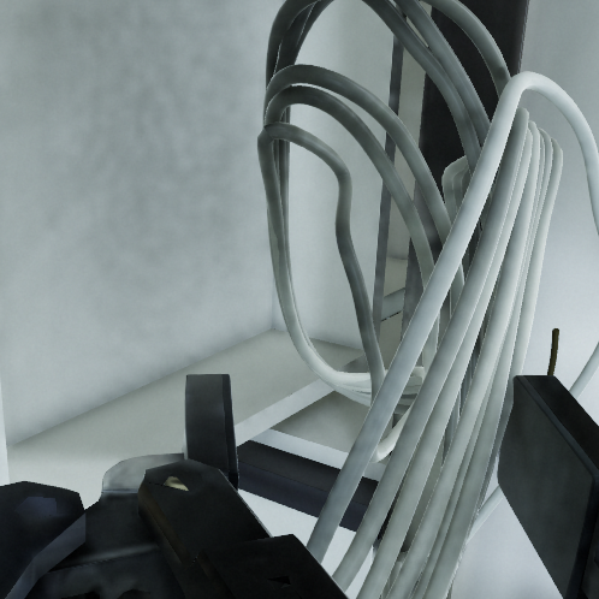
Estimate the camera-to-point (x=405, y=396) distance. 28.0 centimeters
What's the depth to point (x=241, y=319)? 55.5 centimeters
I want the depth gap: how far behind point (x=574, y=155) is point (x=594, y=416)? 13.6 centimeters
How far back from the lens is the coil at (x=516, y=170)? 17.2 centimeters
